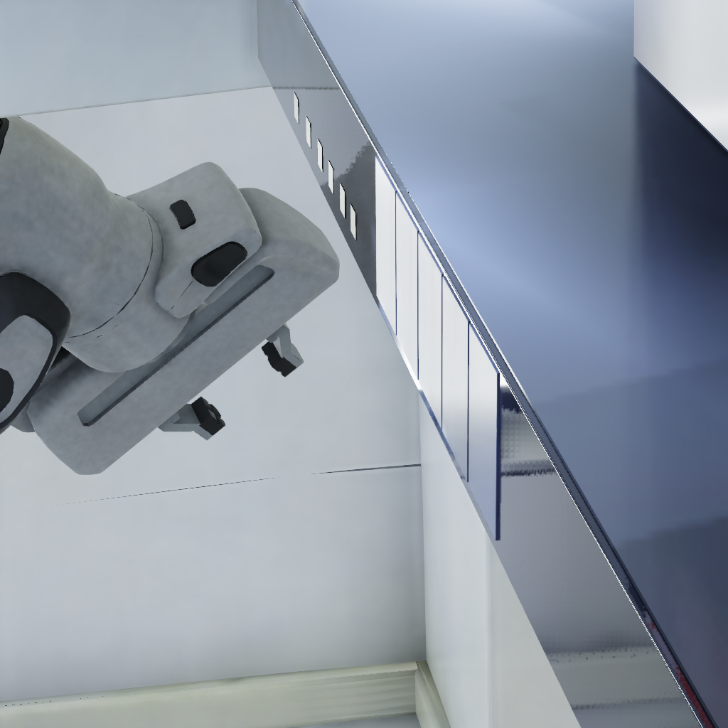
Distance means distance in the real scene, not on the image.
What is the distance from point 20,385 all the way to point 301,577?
0.899 metres

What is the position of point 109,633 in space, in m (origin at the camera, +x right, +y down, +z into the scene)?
(-0.214, 0.227, 2.332)

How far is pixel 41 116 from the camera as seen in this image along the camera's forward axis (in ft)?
7.078

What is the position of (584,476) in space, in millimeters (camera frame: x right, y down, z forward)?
(58, 30, 729)

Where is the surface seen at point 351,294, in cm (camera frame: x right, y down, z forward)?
(-1.0, -5.6, 224.8)

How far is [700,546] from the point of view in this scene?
687 millimetres

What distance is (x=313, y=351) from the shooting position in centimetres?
226.3

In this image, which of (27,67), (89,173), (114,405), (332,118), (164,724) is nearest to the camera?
(332,118)

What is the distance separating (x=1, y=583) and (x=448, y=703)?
0.385 meters

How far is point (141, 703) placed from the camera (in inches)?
92.21

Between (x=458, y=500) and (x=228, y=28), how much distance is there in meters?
0.843

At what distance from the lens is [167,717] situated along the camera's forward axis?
2.351 metres

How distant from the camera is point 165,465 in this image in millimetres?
2283

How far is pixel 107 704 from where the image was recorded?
2.338m

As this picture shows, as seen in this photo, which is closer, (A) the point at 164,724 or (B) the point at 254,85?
(B) the point at 254,85

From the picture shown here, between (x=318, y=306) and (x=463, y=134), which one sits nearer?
(x=463, y=134)

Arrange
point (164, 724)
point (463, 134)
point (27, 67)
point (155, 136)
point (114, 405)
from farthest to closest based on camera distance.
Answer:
point (164, 724) → point (155, 136) → point (114, 405) → point (27, 67) → point (463, 134)

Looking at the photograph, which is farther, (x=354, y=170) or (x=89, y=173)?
(x=89, y=173)

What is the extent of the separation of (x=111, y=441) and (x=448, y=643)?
0.701 m

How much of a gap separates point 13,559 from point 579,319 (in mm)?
1511

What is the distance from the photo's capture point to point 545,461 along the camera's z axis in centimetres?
74.9

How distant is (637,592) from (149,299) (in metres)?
0.873

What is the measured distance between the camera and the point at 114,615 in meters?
2.327
